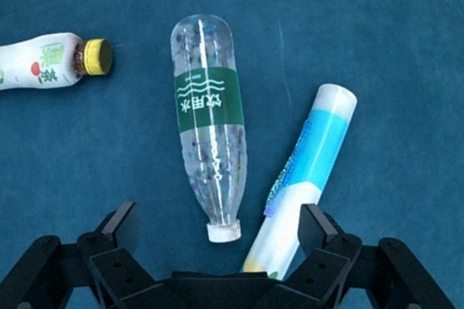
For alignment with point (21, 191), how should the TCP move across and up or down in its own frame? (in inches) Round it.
left: 10 in, down: 2 in

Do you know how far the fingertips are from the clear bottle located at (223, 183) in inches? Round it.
4 in

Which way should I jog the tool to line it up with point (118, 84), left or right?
left

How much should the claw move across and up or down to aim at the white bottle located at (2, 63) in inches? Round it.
left: 10 in, up: 5 in

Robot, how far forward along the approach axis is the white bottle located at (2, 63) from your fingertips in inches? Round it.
5 in

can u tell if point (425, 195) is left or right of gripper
right

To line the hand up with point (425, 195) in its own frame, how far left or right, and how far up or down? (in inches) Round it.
right: 11 in, down: 2 in

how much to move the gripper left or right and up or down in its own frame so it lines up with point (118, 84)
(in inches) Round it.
left: 5 in, up: 3 in

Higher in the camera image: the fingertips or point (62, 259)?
the fingertips

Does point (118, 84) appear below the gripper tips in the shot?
no

